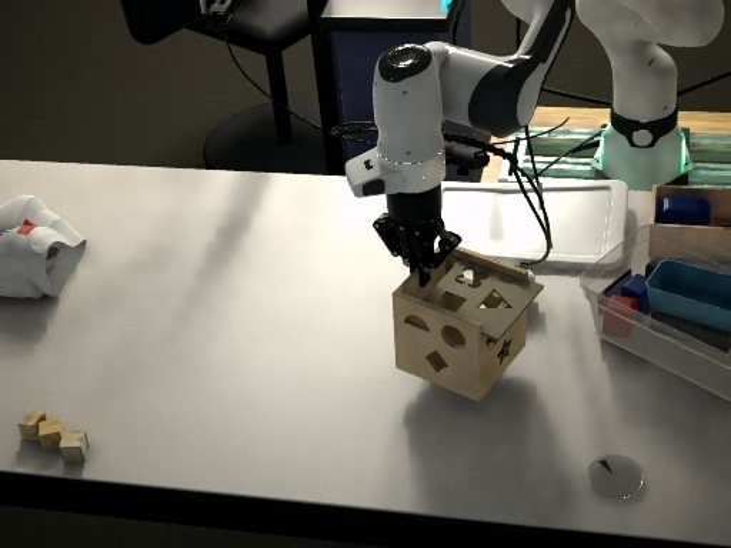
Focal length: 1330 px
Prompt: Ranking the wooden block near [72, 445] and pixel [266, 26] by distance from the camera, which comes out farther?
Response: Pixel [266, 26], by depth.

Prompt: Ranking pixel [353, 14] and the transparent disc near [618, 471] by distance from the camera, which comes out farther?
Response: Pixel [353, 14], by depth.

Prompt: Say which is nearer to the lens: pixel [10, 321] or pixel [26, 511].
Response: Pretty sure it's pixel [10, 321].

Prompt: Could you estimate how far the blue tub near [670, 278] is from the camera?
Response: 1.99 meters.

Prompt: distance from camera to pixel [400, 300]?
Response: Somewhere near 1.82 meters.

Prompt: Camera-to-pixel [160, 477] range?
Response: I'd estimate 1.83 meters.

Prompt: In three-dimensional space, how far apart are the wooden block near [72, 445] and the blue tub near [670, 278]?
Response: About 0.91 meters.

